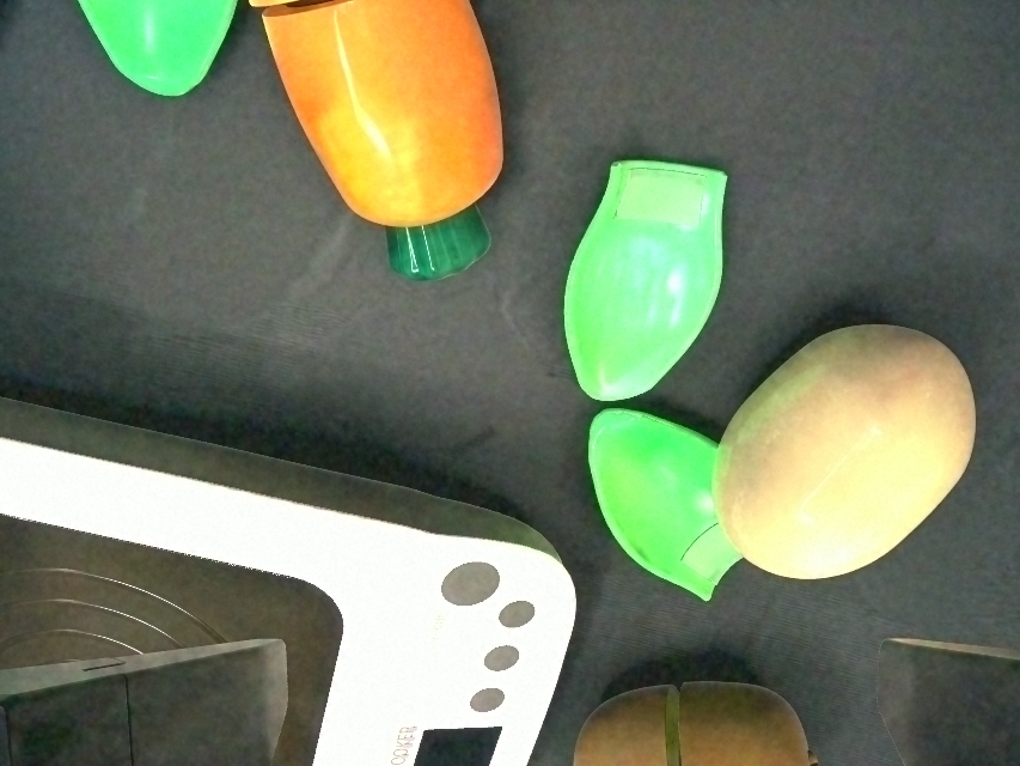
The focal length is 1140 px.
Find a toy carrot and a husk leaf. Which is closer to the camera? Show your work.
Toy carrot: at (401, 84), depth ≈ 19.1 cm
Husk leaf: at (621, 292), depth ≈ 24.5 cm
Comparison: 19.1 < 24.5
Closer: toy carrot
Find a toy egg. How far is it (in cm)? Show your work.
Position in the image: (825, 447)
Edges: (740, 553), (946, 347)
Apparent size = √((946 - 740)² + (553 - 347)²) = 291 px
True size ≈ 5.9 cm
Distance = focal length × true size / apparent size = 1140 × 5.9 / 291 = 23.1 cm
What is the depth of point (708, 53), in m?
0.221
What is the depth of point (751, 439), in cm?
23.3
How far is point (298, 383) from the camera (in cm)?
26.5
